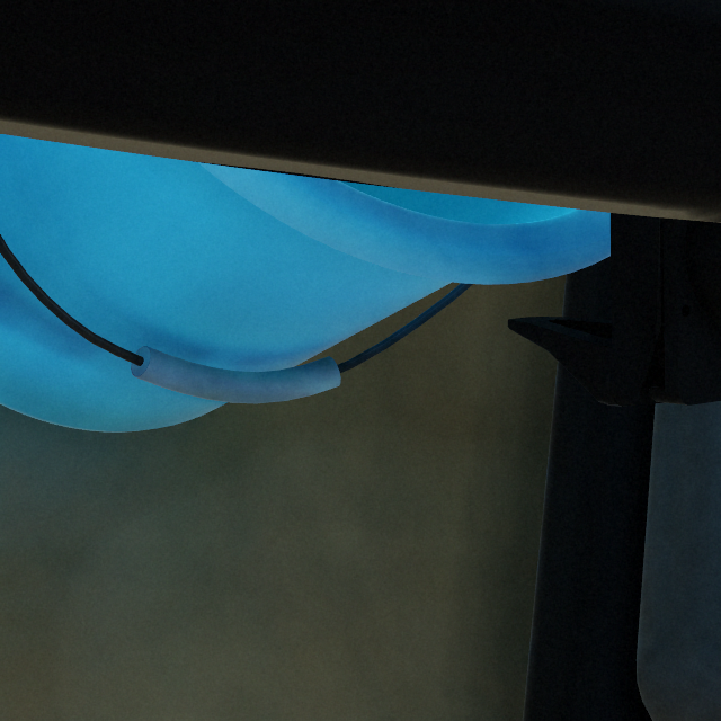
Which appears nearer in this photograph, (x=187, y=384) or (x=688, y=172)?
(x=688, y=172)

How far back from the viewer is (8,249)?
3.412 ft

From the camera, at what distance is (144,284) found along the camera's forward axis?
3.493ft

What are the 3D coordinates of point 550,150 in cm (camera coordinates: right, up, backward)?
(4.1, 4.5, -60.4)

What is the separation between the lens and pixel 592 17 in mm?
581

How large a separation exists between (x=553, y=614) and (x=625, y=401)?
0.366 meters

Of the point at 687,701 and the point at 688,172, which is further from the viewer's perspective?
the point at 687,701

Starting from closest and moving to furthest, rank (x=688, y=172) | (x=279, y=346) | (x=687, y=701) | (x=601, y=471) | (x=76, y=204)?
(x=688, y=172) < (x=76, y=204) < (x=279, y=346) < (x=687, y=701) < (x=601, y=471)

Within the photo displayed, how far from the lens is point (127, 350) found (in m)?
1.083

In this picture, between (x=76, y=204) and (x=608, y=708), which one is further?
(x=608, y=708)

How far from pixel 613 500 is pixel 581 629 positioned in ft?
0.219

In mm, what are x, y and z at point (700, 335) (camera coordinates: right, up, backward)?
(111, 8, -918)

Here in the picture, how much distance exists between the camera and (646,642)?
1.218 metres

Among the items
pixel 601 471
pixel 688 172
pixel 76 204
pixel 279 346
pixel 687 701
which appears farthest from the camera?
pixel 601 471

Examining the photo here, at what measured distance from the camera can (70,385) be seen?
3.784ft

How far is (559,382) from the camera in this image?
4.479 feet

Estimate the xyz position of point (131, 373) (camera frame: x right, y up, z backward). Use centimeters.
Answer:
(-9.2, -0.5, -113.5)

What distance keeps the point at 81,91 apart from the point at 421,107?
76mm

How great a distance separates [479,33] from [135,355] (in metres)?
0.530

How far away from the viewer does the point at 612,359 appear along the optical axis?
93.0 cm

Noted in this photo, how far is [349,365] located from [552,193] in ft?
1.705

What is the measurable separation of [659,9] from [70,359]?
22.75 inches

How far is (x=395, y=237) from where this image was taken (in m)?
0.972
